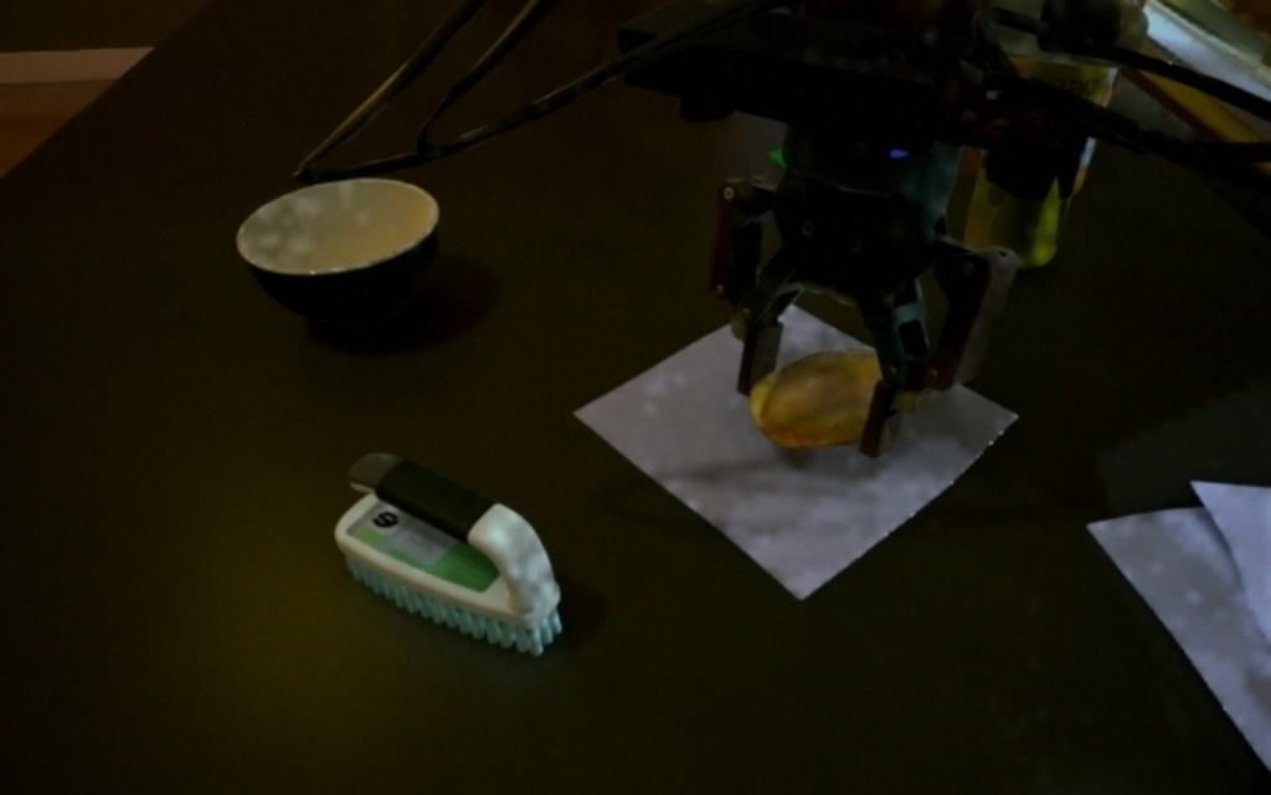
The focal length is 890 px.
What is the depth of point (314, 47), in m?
0.984
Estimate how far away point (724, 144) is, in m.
0.750
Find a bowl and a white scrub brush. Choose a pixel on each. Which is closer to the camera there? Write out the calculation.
Bowl: pixel (348, 231), depth ≈ 57.8 cm
White scrub brush: pixel (448, 544), depth ≈ 37.4 cm
Compare the depths: 37.4 < 57.8
Closer to the camera: white scrub brush
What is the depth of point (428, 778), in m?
0.325
